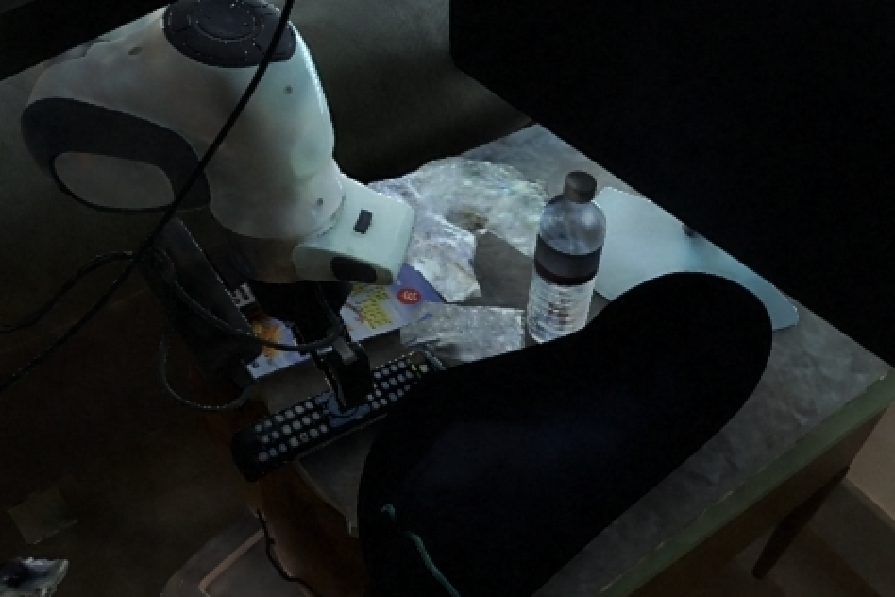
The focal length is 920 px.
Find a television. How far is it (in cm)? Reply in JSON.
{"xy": [810, 27], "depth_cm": 68.7}
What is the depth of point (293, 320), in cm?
68.2
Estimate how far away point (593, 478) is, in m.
0.67
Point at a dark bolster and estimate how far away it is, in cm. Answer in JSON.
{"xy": [523, 448], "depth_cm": 66.0}
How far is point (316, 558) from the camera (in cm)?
90.4
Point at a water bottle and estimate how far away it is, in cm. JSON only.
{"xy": [563, 263], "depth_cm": 84.5}
